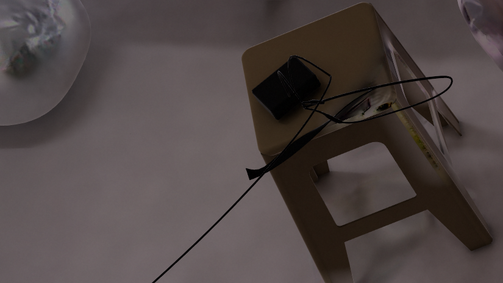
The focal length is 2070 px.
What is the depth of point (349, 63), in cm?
396.3
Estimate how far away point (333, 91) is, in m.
3.930
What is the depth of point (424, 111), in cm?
434.7
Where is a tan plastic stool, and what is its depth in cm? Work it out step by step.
Pixel: (305, 211)
Edge pixels: (288, 209), (452, 165)
Size in pixels = √((452 - 288)² + (209 - 165)²) = 170 px
True size ≈ 33.3 cm
Depth = focal length · true size / size in pixels = 2070 · 33.3 / 170 = 405.5 cm
